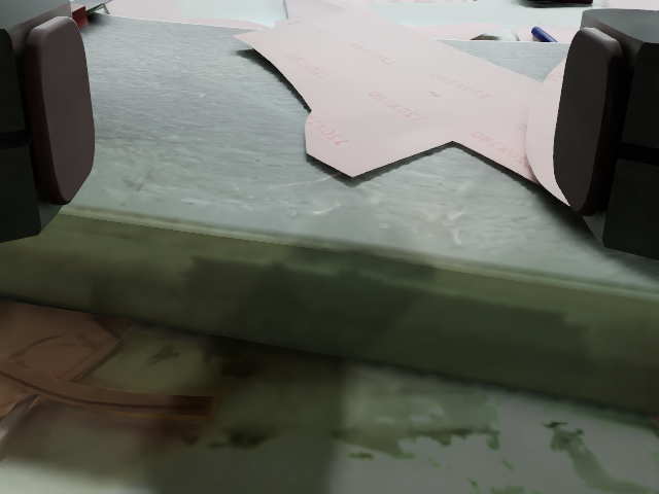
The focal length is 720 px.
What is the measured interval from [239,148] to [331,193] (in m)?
0.046

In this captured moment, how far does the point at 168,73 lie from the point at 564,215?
0.625 feet

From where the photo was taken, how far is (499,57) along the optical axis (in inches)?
14.23

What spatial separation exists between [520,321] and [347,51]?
0.183 meters

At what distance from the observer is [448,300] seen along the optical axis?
22.0 centimetres

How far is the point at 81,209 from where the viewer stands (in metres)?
0.241

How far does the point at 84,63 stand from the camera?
5.45 inches

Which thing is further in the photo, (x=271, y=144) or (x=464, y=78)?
(x=464, y=78)

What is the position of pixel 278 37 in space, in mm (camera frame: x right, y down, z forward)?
(-26, -106, 365)

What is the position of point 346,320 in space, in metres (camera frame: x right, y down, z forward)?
(0.006, 0.024, 0.235)

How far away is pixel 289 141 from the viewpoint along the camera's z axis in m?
0.274

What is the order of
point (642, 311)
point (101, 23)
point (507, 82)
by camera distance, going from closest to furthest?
point (642, 311) → point (507, 82) → point (101, 23)

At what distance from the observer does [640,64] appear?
106 millimetres

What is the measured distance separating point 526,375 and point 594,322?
0.097 feet

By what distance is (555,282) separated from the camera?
0.693ft

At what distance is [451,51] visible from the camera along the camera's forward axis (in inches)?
13.86

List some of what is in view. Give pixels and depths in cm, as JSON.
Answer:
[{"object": "pink offcut sheet", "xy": [421, 95], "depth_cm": 30.8}]
